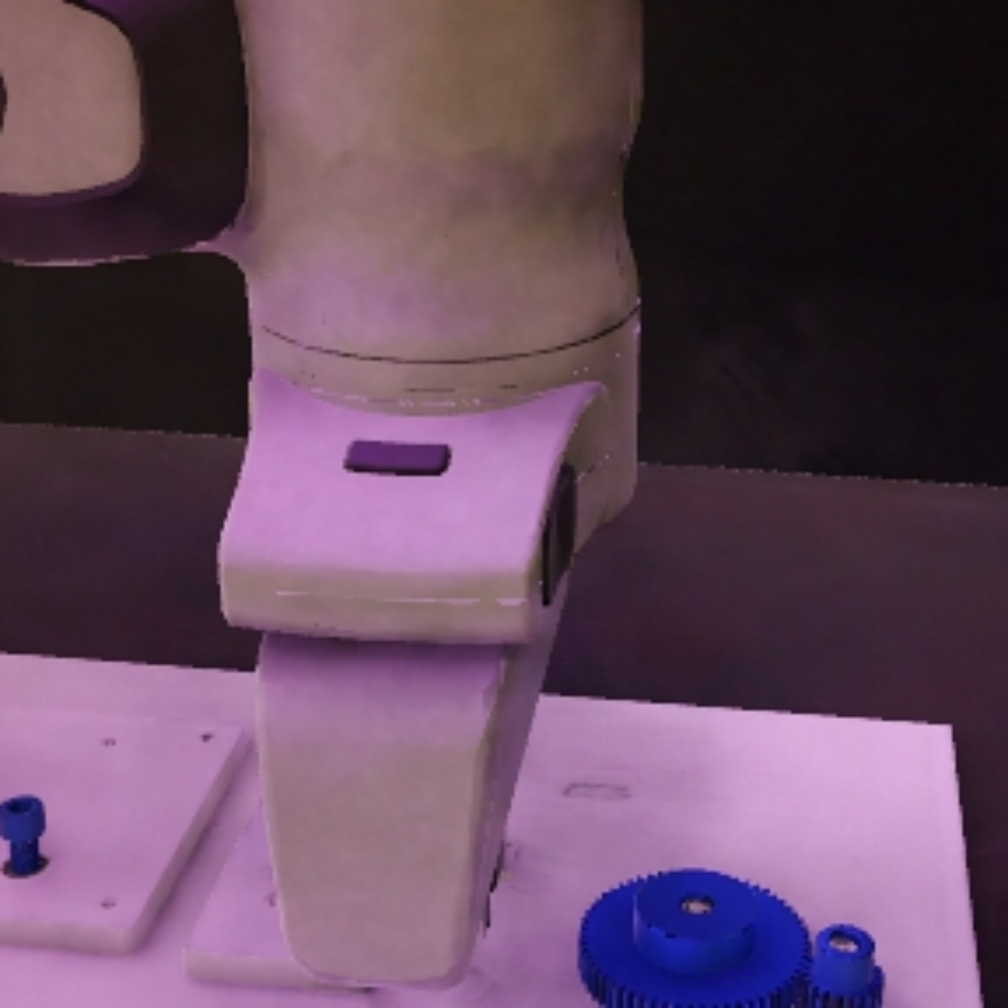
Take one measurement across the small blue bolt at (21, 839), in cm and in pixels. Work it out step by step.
Physical span ≈ 2.2 cm
Opposite edges: (21, 795), (21, 874)
Apparent span = 874 - 795 = 79 px
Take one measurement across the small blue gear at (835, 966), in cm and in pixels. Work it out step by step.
Physical span ≈ 2.0 cm
Opposite edges: (805, 966), (881, 966)
Apparent span = 881 - 805 = 76 px
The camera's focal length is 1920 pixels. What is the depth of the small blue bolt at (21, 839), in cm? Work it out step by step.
Depth = focal length · physical span / apparent span = 1920 · 2.2 / 79 = 53.5 cm
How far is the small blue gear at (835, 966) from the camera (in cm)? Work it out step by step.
Depth = focal length · physical span / apparent span = 1920 · 2.0 / 76 = 50.5 cm
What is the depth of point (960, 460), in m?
1.203
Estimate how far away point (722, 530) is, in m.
0.800
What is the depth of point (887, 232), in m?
1.183
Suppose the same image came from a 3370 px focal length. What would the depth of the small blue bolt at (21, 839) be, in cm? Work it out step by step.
Depth = focal length · physical span / apparent span = 3370 · 2.2 / 79 = 93.8 cm
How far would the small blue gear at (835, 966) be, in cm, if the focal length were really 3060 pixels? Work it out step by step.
Depth = focal length · physical span / apparent span = 3060 · 2.0 / 76 = 80.5 cm
